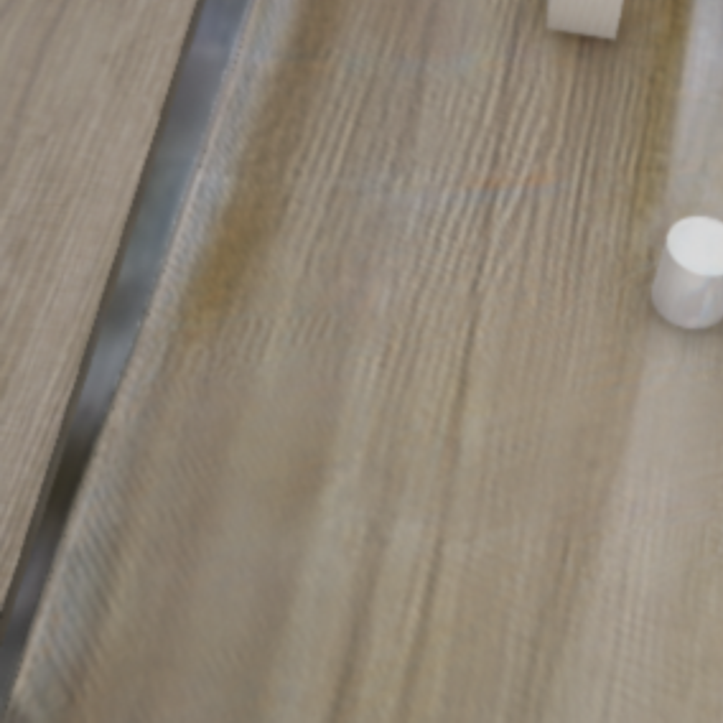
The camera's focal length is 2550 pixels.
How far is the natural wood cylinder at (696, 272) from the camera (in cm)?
91.9
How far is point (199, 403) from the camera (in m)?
0.867
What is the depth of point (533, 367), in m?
0.905
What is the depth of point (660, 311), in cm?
93.1
